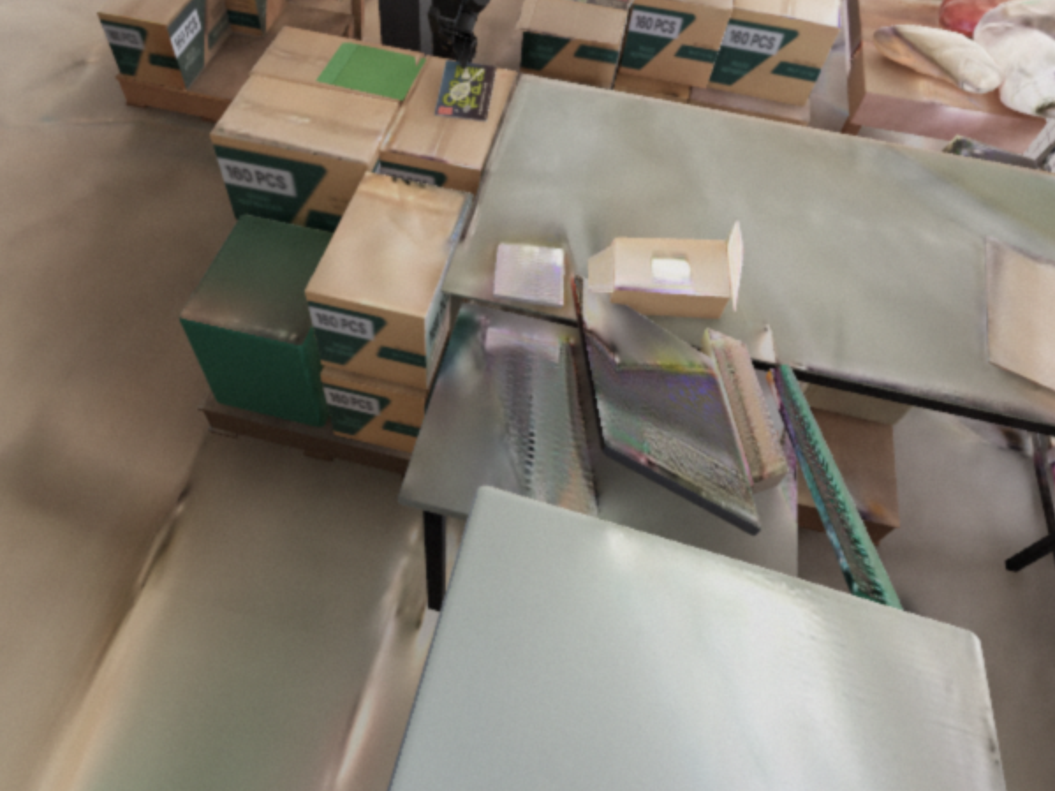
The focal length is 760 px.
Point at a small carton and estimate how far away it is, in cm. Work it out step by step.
Location: (691, 275)
Edge pixels: (592, 292), (741, 264)
Size in pixels = sqrt((741 - 592)^2 + (292 - 264)^2) = 152 px
Actual size: about 34.8 cm
Depth = focal length * actual size / size in pixels = 760 * 34.8 / 152 = 174.0 cm
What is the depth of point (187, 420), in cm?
237.5
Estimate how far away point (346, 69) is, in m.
2.188
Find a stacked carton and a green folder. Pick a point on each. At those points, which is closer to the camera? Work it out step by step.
Stacked carton: pixel (400, 254), depth: about 180.4 cm
Green folder: pixel (374, 71), depth: about 218.9 cm
Comparison: 180.4 < 218.9
Answer: stacked carton
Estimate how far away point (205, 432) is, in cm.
235.3
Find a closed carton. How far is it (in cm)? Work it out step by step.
Location: (781, 6)
Edge pixels: (730, 14), (832, 43)
Size in pixels = sqrt((832 - 730)^2 + (43 - 14)^2) = 106 px
Actual size: about 35.2 cm
Depth = focal length * actual size / size in pixels = 760 * 35.2 / 106 = 252.4 cm
